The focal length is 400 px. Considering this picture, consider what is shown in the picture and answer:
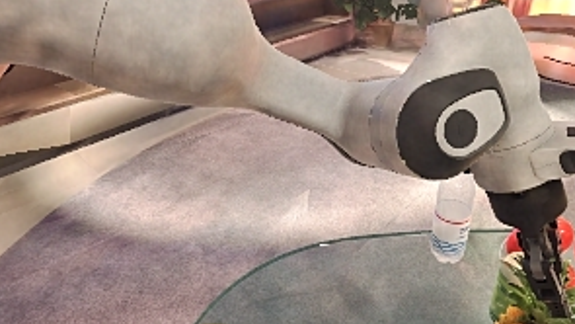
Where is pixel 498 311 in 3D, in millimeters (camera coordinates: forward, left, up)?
(589, -328, -228)

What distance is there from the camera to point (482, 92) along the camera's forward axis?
307 millimetres

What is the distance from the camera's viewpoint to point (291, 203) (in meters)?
1.599

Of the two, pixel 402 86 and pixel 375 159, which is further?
pixel 375 159

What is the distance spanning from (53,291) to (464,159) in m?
1.358

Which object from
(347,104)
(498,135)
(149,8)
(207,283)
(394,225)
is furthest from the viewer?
(394,225)

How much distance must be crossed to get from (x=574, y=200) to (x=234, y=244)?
4.297 feet

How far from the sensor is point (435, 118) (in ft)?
0.988

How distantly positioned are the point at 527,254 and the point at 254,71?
13.56 inches

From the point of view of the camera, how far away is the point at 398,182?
1.668 m

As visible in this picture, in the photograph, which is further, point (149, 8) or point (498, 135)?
point (498, 135)

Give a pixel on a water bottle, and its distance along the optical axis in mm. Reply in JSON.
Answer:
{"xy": [449, 215], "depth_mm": 668}

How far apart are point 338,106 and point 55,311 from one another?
118.7 cm

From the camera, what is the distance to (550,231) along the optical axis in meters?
0.393

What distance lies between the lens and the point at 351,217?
1.489m

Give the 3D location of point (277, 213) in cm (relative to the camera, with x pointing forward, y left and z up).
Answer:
(155.1, 2.0, -19.3)

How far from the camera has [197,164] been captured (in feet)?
6.355

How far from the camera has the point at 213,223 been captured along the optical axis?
1534 mm
